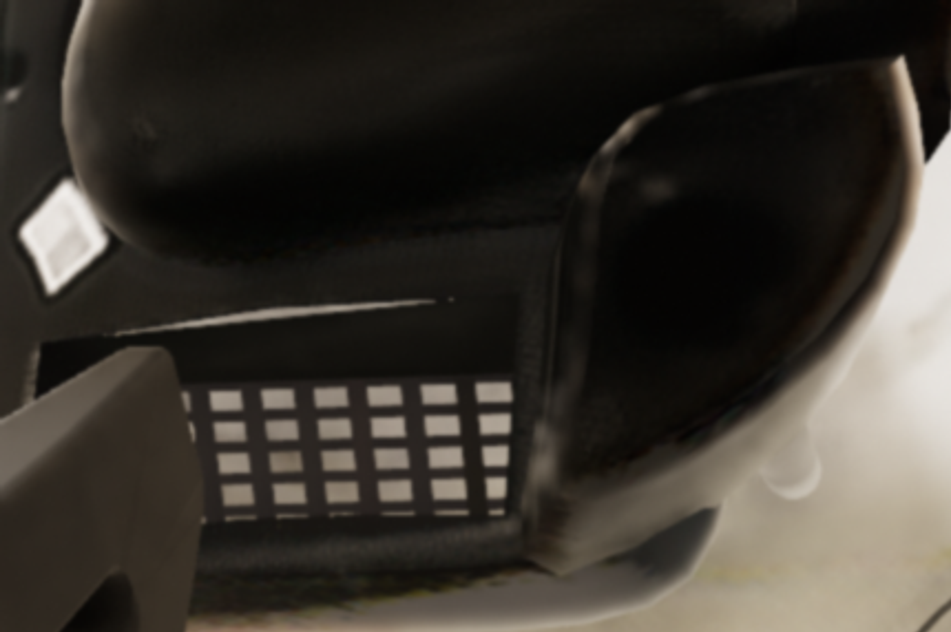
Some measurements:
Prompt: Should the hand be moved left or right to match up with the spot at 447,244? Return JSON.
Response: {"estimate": "left"}

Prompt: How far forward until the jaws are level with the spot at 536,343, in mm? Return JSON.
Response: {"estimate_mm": 48}

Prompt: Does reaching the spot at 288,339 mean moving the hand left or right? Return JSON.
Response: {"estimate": "left"}

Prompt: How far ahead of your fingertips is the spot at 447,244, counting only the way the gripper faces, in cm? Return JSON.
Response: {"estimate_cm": 6.2}

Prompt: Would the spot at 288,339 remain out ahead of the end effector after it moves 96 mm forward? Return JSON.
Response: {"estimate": false}

